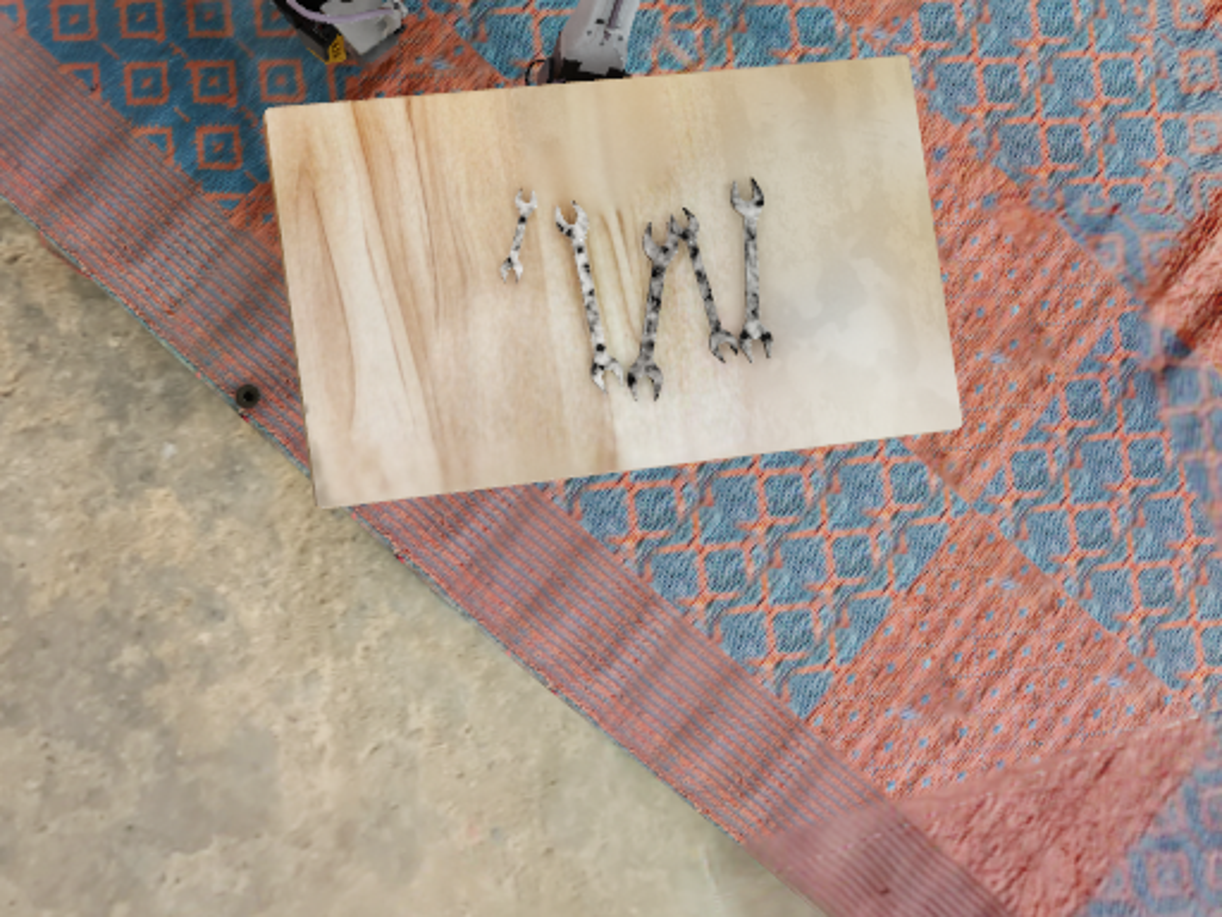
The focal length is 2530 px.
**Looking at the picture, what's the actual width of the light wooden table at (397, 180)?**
around 0.38 meters

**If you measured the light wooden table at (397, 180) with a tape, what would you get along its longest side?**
around 0.64 meters

